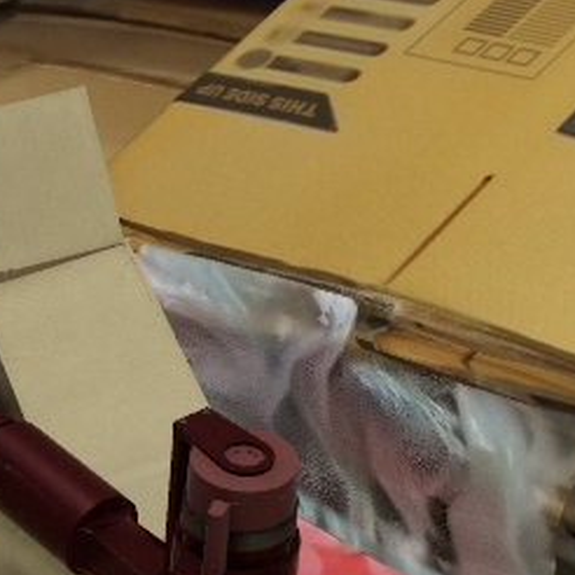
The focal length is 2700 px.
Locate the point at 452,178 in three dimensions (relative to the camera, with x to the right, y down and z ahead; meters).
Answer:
(0.135, -0.089, 2.209)

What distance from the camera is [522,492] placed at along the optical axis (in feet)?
6.727

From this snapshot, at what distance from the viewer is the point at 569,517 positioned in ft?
6.742

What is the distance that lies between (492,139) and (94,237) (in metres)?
0.357

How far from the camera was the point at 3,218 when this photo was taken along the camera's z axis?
2085mm

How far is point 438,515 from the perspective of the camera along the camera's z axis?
213.1cm

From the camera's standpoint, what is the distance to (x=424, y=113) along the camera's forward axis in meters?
2.288

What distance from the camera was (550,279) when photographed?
2.083 metres

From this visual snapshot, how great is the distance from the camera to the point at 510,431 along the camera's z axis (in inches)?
80.98

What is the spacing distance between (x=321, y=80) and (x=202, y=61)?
0.481m

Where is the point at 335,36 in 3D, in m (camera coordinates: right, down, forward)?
(0.043, -0.224, 2.407)

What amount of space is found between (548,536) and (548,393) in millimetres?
110

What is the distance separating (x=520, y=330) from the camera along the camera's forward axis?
2.044m

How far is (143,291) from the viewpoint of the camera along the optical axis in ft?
6.773

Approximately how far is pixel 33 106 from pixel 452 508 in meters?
0.453

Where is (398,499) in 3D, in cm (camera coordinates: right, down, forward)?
(8.8, 16.8, 215.6)
